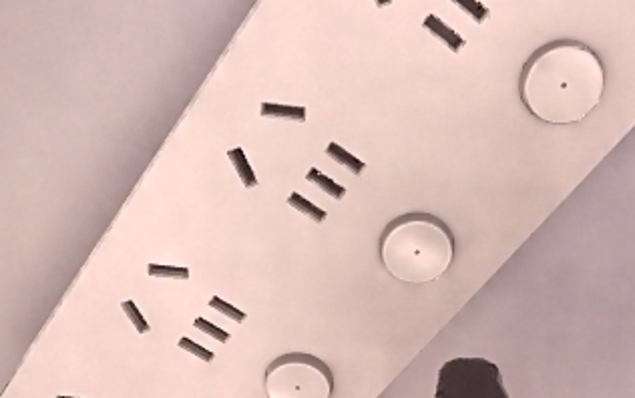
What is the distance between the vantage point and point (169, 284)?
0.15 metres

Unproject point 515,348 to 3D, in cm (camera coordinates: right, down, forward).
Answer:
(5.2, 4.0, 18.7)

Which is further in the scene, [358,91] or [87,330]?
[87,330]

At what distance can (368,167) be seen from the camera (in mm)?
138

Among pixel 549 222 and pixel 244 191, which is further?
pixel 549 222

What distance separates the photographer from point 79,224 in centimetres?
18.5

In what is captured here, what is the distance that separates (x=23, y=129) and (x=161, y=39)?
4.0 centimetres

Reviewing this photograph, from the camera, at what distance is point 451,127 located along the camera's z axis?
0.438 feet

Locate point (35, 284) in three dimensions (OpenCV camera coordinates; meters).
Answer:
(-0.071, 0.022, 0.194)

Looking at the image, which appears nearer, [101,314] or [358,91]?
[358,91]

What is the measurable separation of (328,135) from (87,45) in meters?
0.06

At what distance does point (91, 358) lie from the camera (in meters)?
0.16

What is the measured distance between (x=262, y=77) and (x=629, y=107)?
67 mm

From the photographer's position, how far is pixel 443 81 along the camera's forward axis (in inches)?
5.13

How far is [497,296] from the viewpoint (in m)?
0.18

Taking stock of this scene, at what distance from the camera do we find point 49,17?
16.6 centimetres
